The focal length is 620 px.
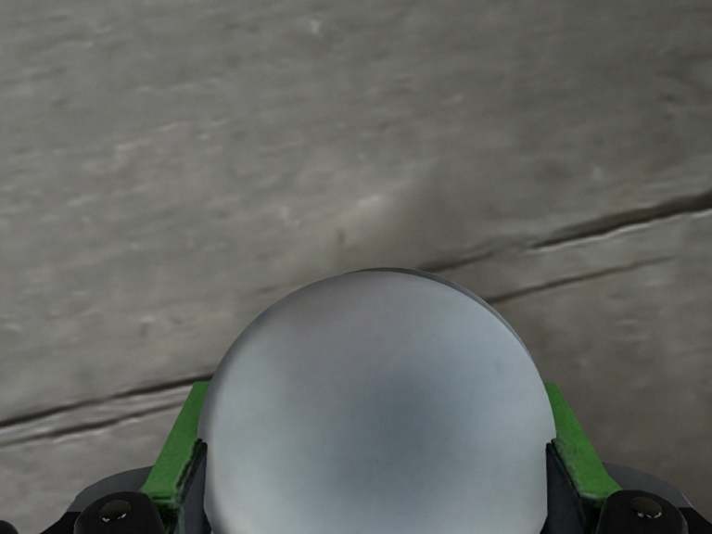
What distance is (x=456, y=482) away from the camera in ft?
0.358

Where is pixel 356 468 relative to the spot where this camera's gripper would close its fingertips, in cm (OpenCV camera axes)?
(-0.4, 0.1, -3.7)

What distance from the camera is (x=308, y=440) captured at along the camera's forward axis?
0.109m

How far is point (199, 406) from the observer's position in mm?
125

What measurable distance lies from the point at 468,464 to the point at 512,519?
0.045 ft

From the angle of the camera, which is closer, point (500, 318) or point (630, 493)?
point (630, 493)

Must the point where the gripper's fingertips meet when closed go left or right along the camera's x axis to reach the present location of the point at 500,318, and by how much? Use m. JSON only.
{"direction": "right", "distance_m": 0.024}

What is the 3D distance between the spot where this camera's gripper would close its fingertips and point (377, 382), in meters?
0.037

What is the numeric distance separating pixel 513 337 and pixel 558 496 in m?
0.028

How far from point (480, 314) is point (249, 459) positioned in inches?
1.96

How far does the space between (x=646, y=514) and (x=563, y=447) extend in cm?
2.1

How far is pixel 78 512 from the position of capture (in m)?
0.100

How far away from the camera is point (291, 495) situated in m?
0.109

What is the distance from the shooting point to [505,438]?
0.111 m

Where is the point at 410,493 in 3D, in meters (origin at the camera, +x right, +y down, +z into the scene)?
(0.010, 0.040, 0.108)

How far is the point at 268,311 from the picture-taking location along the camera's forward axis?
11.6cm

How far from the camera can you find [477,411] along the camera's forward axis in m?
0.111

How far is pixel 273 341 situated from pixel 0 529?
0.050 m

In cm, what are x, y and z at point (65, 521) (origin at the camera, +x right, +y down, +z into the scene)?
(-4.6, 4.1, 9.8)

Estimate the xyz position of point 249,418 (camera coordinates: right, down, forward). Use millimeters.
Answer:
(-19, 27, 112)

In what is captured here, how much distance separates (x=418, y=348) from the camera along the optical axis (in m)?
0.111
